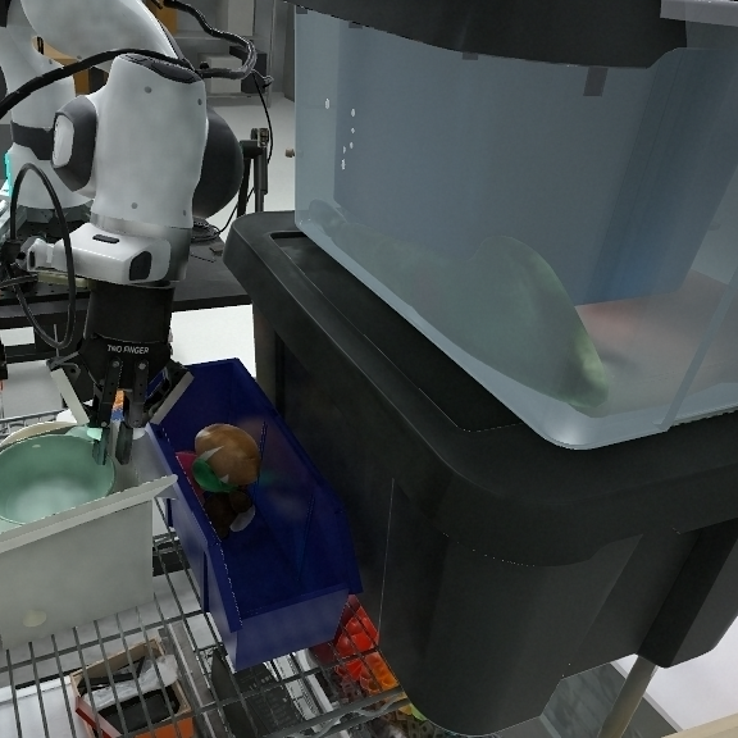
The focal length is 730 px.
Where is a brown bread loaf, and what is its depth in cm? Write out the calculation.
Location: (242, 459)
Endpoints: (212, 470), (250, 435)
Span in pixels = sqrt((250 - 212)^2 + (470 - 435)^2) = 52 px
True span ≈ 5.5 cm
Depth = focal length * true span / span in pixels = 730 * 5.5 / 52 = 77.2 cm
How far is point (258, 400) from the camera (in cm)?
81.1
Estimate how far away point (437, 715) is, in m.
0.620
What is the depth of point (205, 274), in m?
1.313
